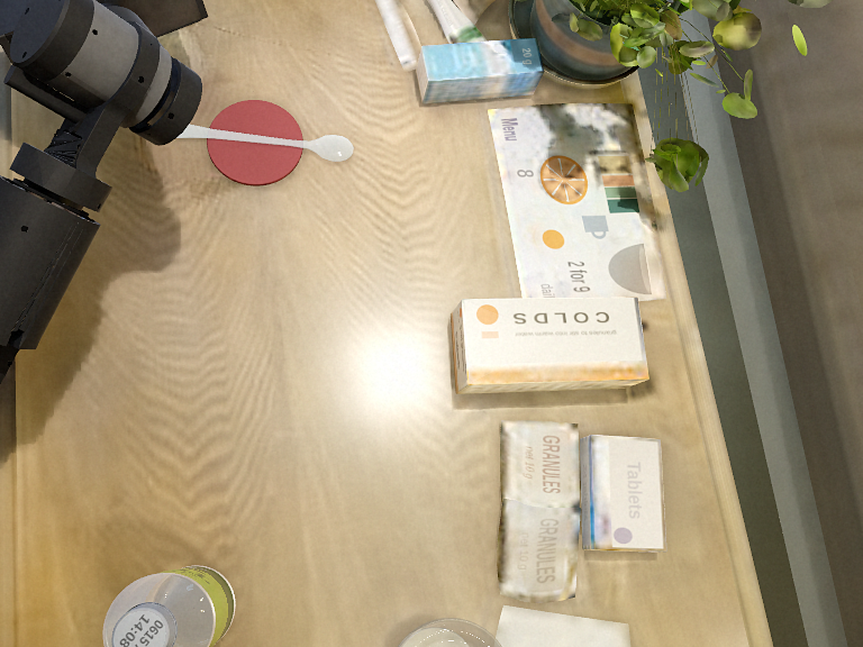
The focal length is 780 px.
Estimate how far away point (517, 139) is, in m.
0.774
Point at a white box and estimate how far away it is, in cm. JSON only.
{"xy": [599, 352], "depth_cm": 67.2}
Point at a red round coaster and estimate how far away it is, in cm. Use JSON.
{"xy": [255, 164], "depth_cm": 72.3}
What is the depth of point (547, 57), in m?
0.792
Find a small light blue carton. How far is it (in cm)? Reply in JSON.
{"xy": [461, 78], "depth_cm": 73.9}
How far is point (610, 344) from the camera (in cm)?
67.6
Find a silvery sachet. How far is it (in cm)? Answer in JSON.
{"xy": [535, 464], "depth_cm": 68.5}
